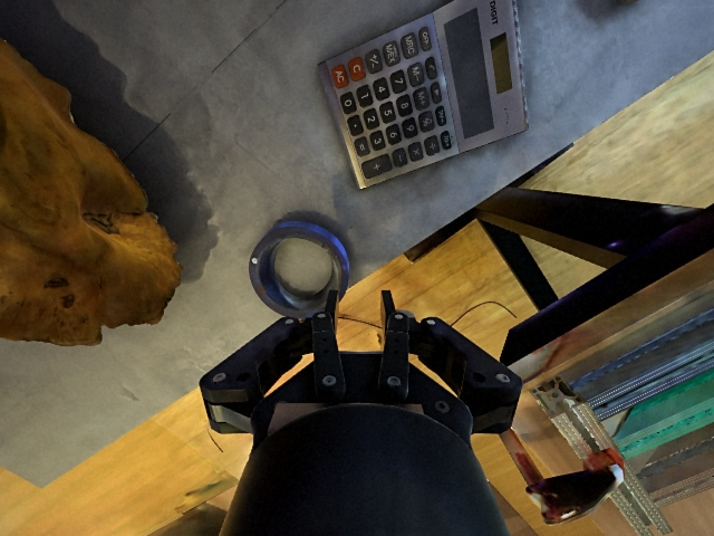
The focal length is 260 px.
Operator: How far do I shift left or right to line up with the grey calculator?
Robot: Right: 66 mm.
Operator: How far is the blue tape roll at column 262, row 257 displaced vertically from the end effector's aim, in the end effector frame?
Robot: Up: 20 mm.
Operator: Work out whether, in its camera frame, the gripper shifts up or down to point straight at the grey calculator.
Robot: Up.
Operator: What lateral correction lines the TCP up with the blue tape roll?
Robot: Left: 90 mm.
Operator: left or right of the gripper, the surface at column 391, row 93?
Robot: Right.
